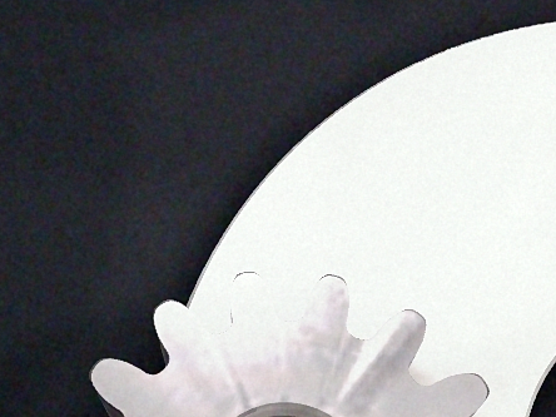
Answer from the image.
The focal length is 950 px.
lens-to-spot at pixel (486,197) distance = 0.127 metres
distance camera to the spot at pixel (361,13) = 0.150 metres
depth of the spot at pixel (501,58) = 0.137 metres
